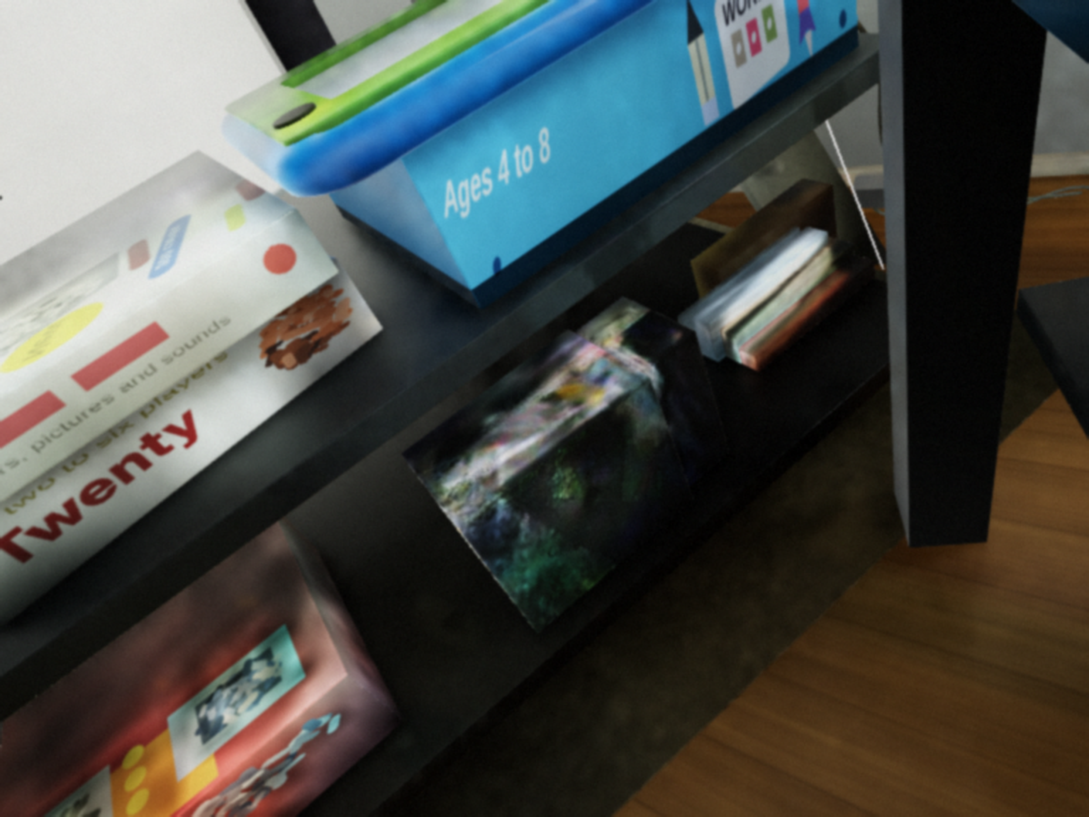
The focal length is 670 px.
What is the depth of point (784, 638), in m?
0.475
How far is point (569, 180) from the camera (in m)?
0.357
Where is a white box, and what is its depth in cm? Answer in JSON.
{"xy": [65, 334], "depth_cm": 30.8}
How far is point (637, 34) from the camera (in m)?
0.342
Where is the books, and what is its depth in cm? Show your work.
Pixel: (796, 257)
Edges: (736, 227), (812, 328)
Size in the image = sqrt((812 - 736)**2 + (328 - 227)**2) = 126 px
Actual size ~ 11.3 cm
Distance from the camera = focal length * actual size / size in the image = 670 * 11.3 / 126 = 60.1 cm
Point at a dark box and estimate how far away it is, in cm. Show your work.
Pixel: (560, 431)
Edges: (468, 544), (657, 400)
Size in the image = sqrt((657 - 468)**2 + (544 - 400)**2) = 238 px
Actual size ~ 14.2 cm
Distance from the camera = focal length * actual size / size in the image = 670 * 14.2 / 238 = 40.0 cm
